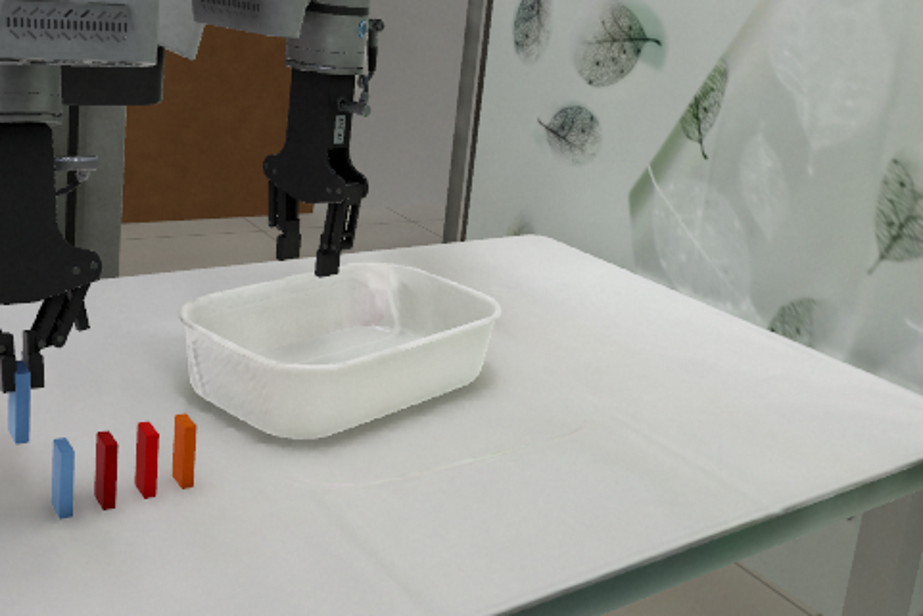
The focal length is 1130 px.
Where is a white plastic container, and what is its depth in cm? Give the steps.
Pixel: (361, 367)
Edge pixels: (190, 382), (500, 313)
Size in the image = √((500 − 190)² + (382 − 313)²) = 318 px
Actual size ≈ 24.3 cm
Depth = focal length × actual size / size in the image = 1130 × 24.3 / 318 = 86.3 cm
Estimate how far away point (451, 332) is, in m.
0.85
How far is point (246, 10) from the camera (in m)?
0.72
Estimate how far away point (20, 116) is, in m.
0.61
